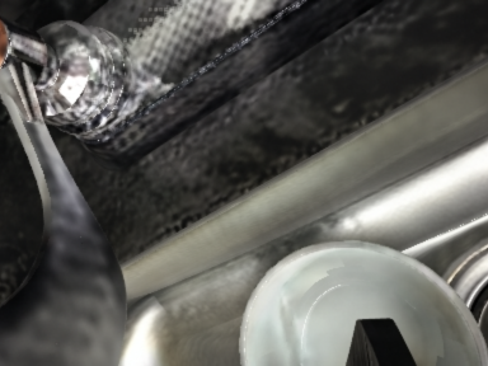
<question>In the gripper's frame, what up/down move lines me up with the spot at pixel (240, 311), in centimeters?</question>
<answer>Down 15.5 centimeters.</answer>
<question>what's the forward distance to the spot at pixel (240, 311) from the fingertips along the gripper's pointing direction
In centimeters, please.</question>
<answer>15.1 centimeters.</answer>
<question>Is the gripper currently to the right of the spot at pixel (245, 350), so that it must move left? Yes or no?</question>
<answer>No.</answer>
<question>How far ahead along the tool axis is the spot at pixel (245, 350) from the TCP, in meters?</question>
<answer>0.100 meters.</answer>
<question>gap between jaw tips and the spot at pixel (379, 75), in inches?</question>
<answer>3.8 inches.</answer>
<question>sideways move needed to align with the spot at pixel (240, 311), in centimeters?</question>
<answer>Right 3.8 centimeters.</answer>
